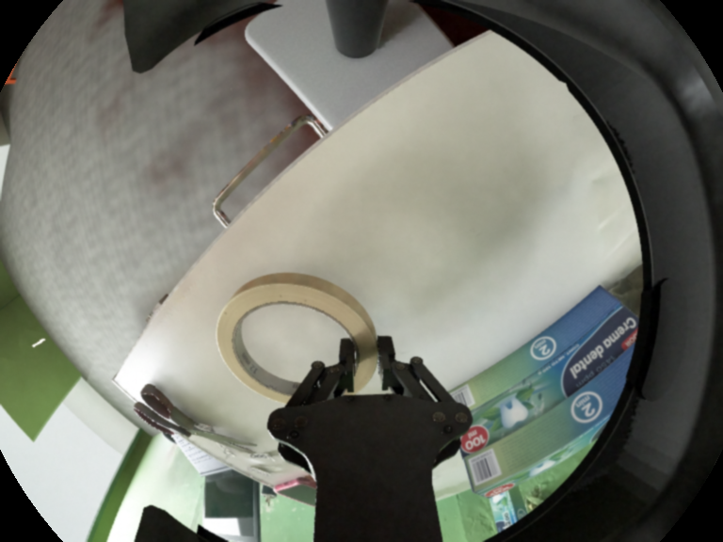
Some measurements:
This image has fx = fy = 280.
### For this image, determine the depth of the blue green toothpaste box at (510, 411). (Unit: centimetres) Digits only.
17.9

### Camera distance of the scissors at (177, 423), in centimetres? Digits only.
24.0

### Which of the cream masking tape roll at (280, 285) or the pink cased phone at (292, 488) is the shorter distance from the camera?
cream masking tape roll

